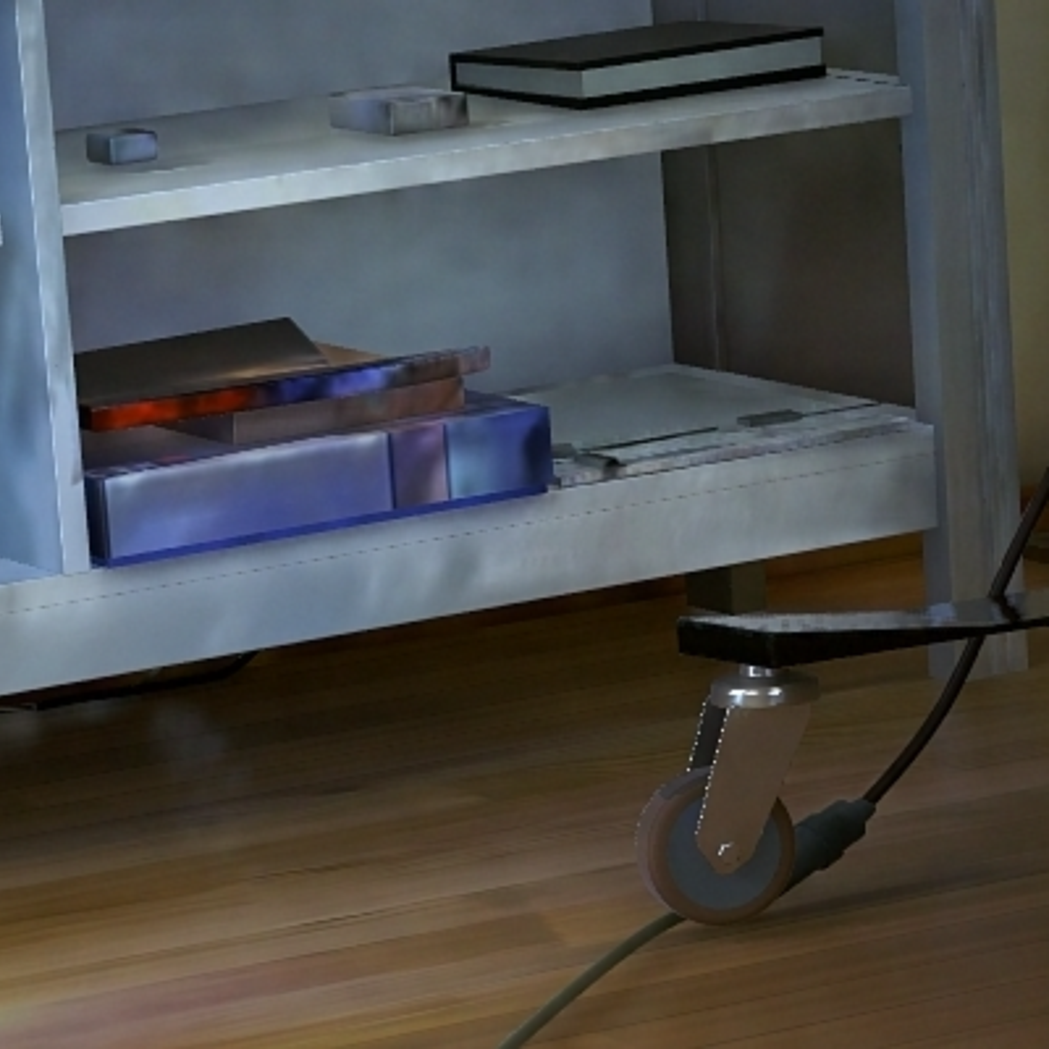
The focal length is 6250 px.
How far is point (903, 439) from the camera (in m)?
3.455
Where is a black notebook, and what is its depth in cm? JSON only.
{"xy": [701, 53], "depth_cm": 345.5}
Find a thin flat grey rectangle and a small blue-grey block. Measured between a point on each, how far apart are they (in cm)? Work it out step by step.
Thin flat grey rectangle: at (662, 428), depth ≈ 347.8 cm
Small blue-grey block: at (127, 145), depth ≈ 333.6 cm
Difference in the image plane ≈ 33.1 cm
Depth difference = 347.8 − 333.6 = 14.2 cm
Distance = √(difference in the image plane² + depth difference²) = √(33.1² + 14.2²) = 36.0 cm
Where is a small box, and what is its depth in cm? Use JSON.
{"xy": [368, 106], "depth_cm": 338.9}
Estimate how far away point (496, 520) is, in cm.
333.9
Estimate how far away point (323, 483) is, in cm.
327.5
